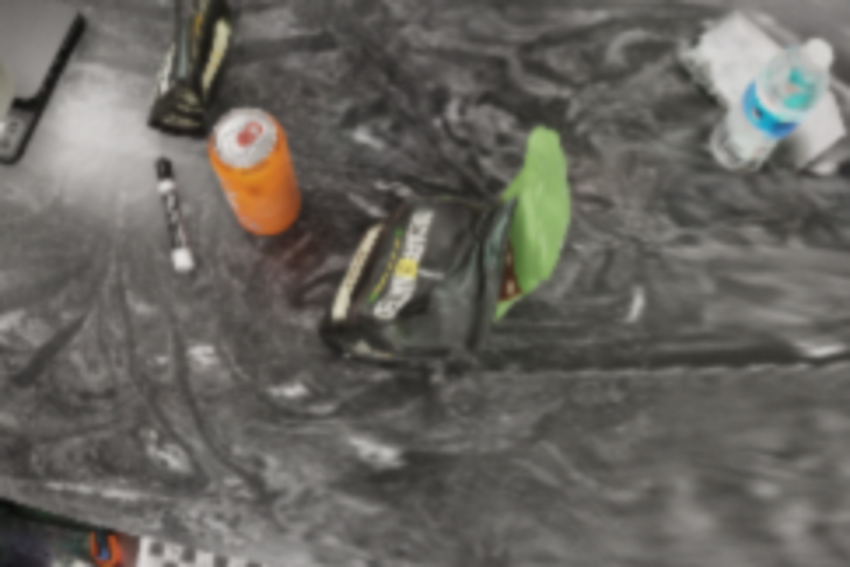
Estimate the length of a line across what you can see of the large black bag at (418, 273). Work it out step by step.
Physical span ≈ 13.3 cm
Endpoints: (418, 199), (418, 359)
Span in pixels = 359 − 199 = 160 px
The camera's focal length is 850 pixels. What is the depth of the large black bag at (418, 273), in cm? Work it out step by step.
Depth = focal length × physical span / span in pixels = 850 × 13.3 / 160 = 70.7 cm
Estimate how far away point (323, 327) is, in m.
0.739
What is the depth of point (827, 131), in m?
0.924
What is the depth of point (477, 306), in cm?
64.0
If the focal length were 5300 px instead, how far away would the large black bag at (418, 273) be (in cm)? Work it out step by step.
Depth = focal length × physical span / span in pixels = 5300 × 13.3 / 160 = 440.6 cm
